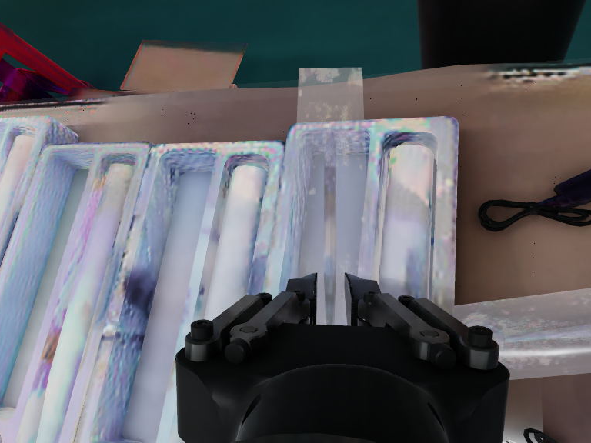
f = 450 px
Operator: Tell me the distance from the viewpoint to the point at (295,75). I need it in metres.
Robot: The point at (295,75) sits about 1.35m away.
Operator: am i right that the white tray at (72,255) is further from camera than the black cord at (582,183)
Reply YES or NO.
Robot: YES
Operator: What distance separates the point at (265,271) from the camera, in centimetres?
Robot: The point at (265,271) sits about 27cm away.
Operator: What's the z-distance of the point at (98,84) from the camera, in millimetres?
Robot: That's 1596mm.
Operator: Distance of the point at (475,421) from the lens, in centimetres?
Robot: It's about 11cm away.
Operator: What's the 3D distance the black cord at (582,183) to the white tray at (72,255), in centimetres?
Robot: Straight line: 33cm.
